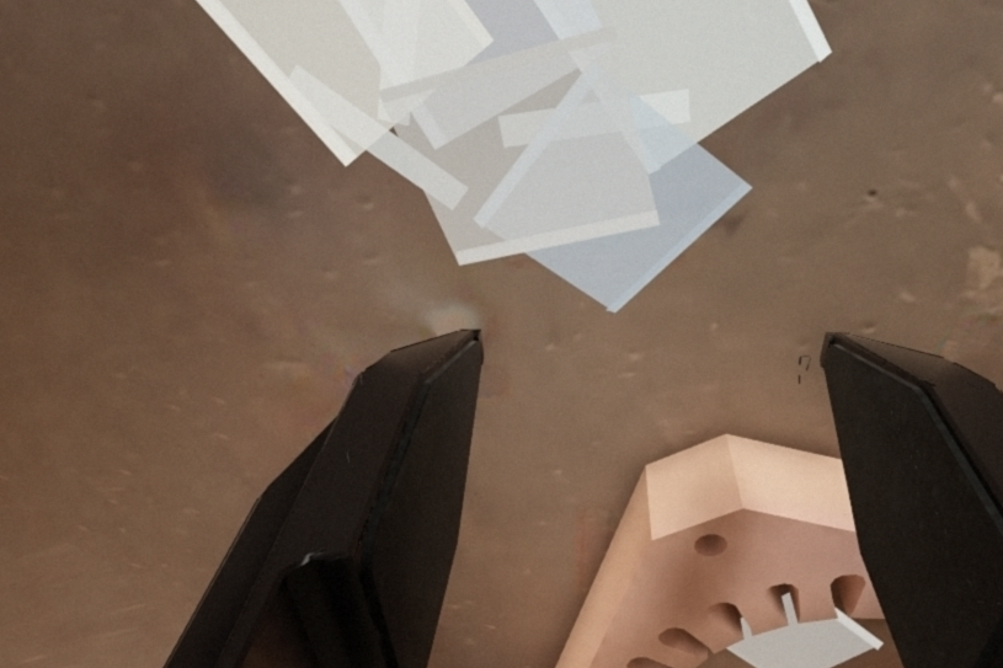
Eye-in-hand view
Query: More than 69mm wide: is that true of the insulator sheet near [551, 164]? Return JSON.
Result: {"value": false}
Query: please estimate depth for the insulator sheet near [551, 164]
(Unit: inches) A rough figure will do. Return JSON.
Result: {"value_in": 4}
